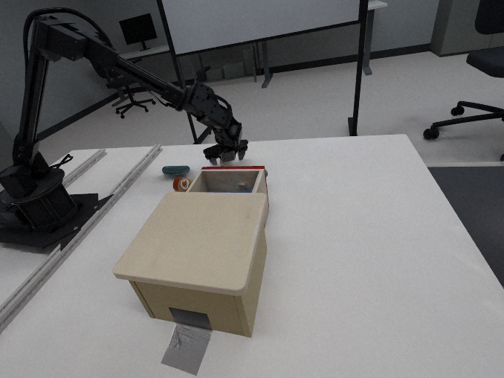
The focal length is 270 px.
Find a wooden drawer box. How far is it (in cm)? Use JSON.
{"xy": [221, 274], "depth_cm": 25.7}
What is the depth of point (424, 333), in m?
0.273
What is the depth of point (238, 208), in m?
0.335
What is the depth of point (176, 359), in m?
0.302
